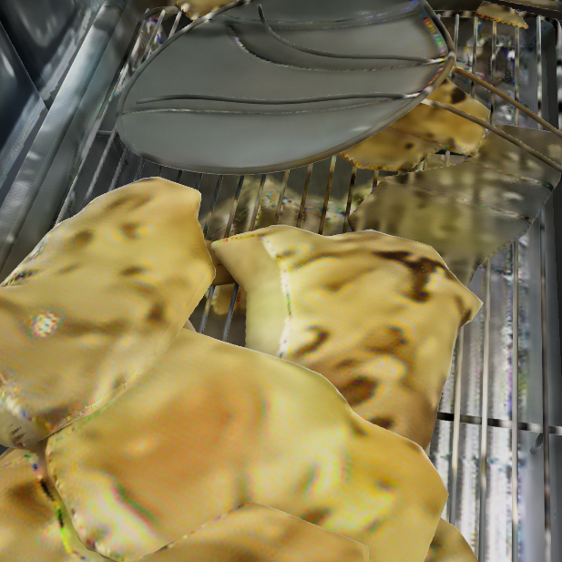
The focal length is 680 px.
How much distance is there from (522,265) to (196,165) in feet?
0.53

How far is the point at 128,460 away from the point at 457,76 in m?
0.30

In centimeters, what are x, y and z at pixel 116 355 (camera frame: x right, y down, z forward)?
(-4.8, 2.2, 19.9)

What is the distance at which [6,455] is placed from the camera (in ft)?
0.73

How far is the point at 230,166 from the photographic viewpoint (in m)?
0.28

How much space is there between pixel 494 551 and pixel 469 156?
0.17m

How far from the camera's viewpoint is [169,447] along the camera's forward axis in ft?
0.67

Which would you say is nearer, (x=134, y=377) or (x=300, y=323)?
(x=134, y=377)

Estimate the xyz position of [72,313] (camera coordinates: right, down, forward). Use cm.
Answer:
(-6.4, 1.0, 20.9)

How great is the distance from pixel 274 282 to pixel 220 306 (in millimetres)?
69

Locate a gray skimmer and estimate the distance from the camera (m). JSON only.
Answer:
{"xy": [281, 78], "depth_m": 0.342}

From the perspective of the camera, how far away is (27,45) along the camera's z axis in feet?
1.20

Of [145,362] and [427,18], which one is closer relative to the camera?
[145,362]

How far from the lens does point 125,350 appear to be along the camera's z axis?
199mm

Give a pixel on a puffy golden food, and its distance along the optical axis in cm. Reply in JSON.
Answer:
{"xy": [60, 346], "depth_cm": 20.4}

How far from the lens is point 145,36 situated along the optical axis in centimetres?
41.5

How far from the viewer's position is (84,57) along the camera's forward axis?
0.37 m

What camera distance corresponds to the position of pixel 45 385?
20.0 cm

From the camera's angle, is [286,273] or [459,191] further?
[459,191]
